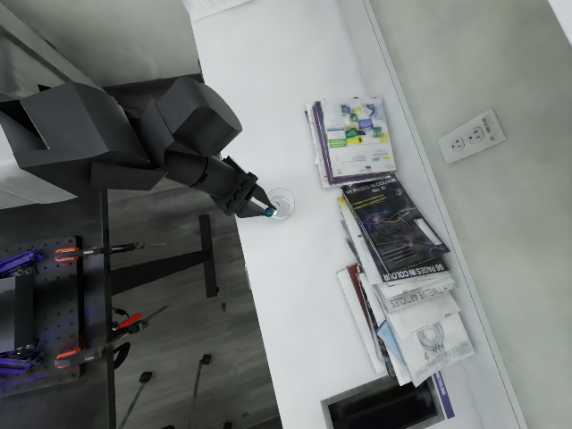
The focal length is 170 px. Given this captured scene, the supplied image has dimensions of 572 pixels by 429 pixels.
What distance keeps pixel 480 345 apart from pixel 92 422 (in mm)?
950

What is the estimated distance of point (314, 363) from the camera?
497 millimetres

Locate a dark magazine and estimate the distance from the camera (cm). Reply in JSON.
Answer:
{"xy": [392, 214], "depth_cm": 52.7}

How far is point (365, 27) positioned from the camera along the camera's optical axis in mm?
580

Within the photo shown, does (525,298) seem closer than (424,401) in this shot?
Yes

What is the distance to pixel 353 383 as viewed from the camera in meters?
0.498

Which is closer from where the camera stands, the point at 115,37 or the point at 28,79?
the point at 28,79

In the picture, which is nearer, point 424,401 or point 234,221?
point 424,401

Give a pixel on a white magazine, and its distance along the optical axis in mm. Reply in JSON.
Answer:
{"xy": [445, 283], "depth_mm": 465}

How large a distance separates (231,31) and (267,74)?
215 millimetres

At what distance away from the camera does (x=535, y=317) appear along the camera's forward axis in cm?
36.8

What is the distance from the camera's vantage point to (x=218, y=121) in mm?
173

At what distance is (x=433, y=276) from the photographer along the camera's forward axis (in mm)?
467

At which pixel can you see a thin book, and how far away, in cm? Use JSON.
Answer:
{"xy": [368, 134], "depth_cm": 56.1}

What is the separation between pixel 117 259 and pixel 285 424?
1511 mm

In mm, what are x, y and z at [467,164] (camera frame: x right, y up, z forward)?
(448, 124, 419)

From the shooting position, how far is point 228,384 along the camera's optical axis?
3.998 feet

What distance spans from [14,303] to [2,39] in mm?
1229

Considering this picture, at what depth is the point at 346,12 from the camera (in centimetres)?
64.8

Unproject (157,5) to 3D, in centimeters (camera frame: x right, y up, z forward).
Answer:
(-74.9, 121.8, 99.2)
